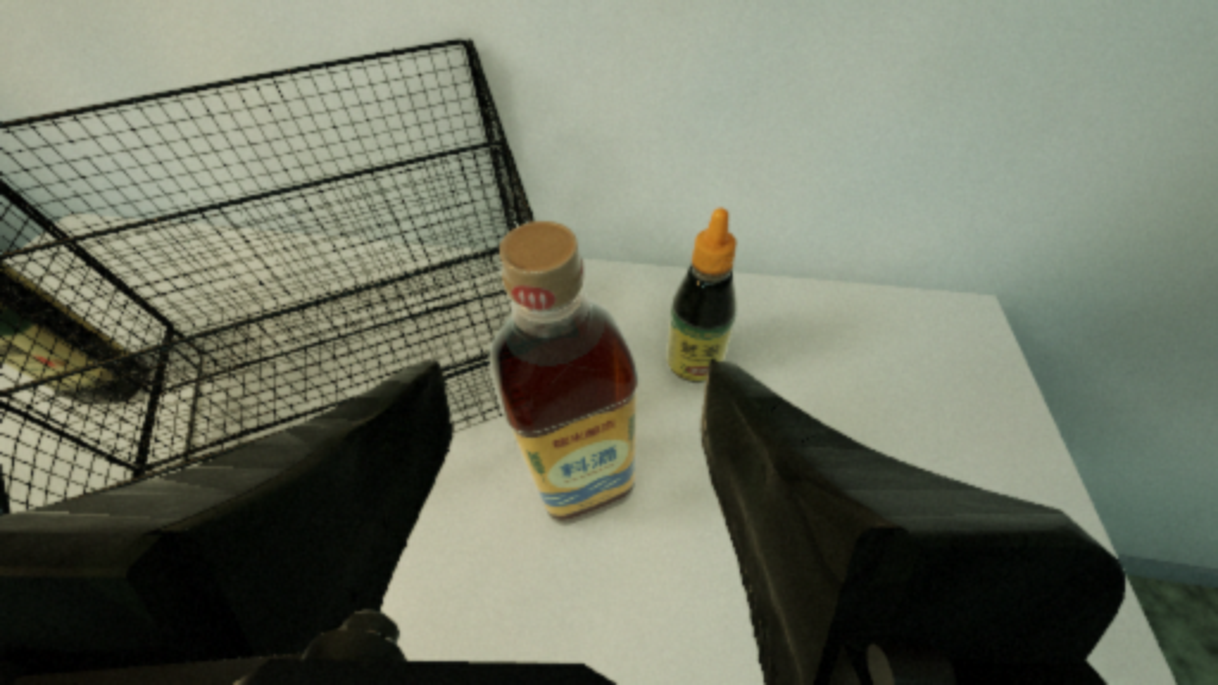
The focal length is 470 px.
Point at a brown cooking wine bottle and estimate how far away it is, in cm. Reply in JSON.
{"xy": [579, 400], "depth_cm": 23.6}
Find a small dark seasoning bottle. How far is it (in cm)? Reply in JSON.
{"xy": [712, 327], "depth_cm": 38.2}
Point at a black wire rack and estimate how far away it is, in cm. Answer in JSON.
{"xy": [505, 155], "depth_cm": 37.1}
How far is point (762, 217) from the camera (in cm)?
48.1
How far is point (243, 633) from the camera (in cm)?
5.0
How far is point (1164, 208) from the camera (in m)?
0.407
